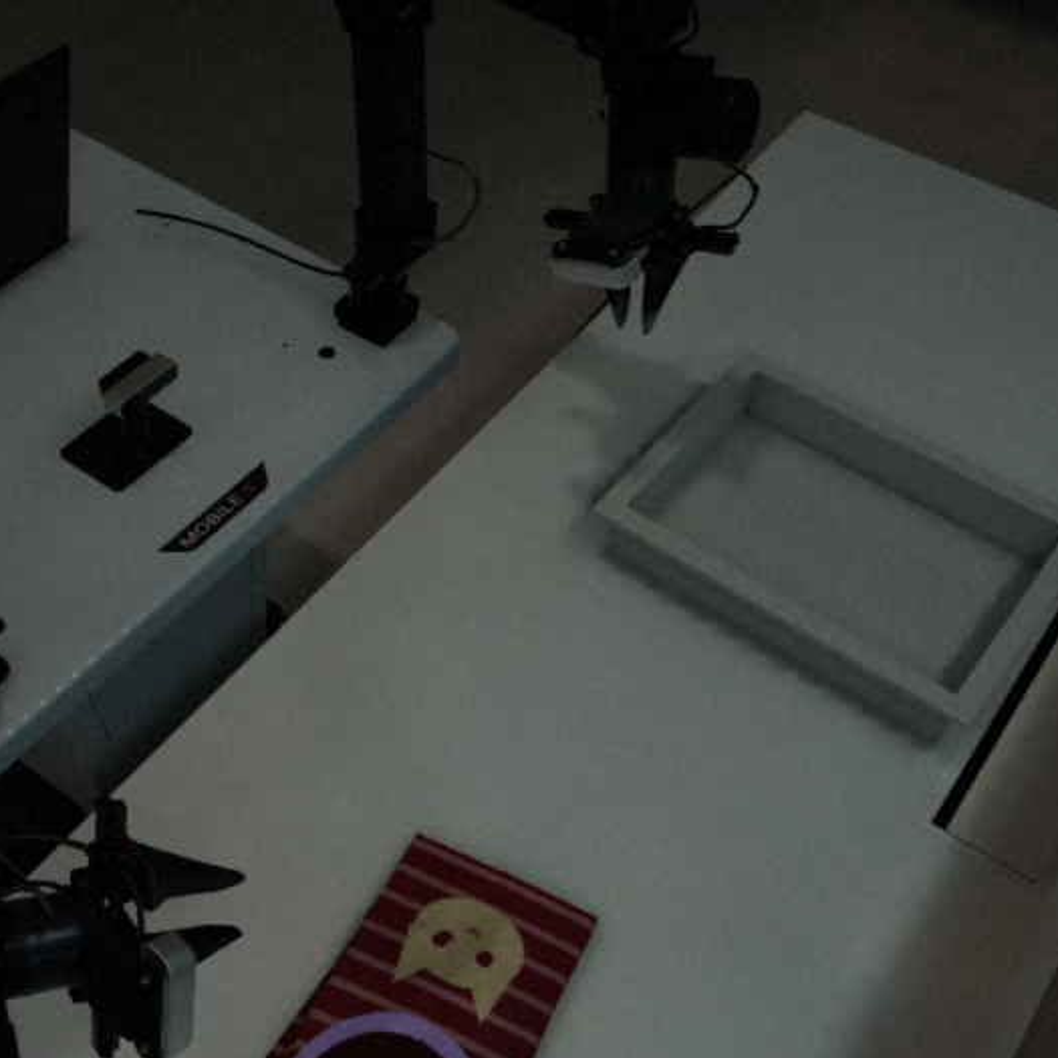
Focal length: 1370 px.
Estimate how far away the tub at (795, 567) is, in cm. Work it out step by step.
True size ≈ 37.1 cm
Opposite edges: (668, 431), (1025, 641)
Apparent size = sqrt((1025 - 668)^2 + (641 - 431)^2) = 414 px
Depth = focal length * true size / apparent size = 1370 * 37.1 / 414 = 122.8 cm
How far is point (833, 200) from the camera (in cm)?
165.0
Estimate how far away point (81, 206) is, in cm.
160.1
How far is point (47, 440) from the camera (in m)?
1.375
